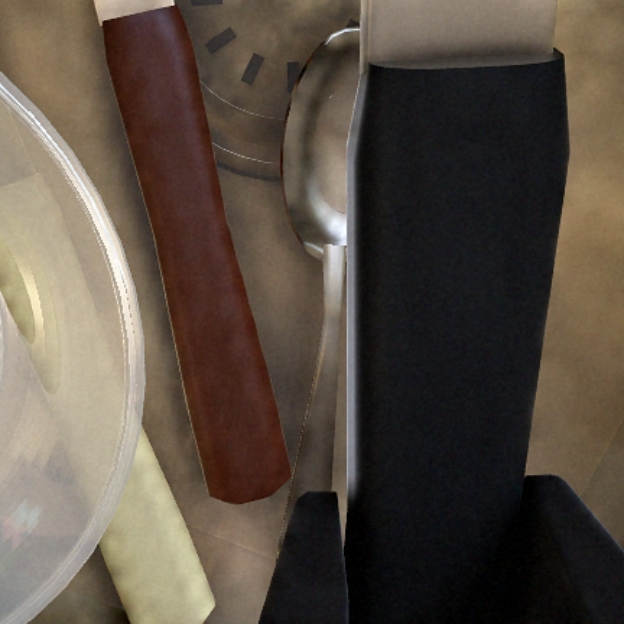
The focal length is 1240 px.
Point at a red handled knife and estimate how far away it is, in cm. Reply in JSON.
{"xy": [146, 81], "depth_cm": 22.2}
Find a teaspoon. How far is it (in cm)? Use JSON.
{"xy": [331, 62], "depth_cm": 23.1}
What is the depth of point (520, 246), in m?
0.090
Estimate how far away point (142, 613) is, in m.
0.244
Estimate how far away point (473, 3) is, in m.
0.085
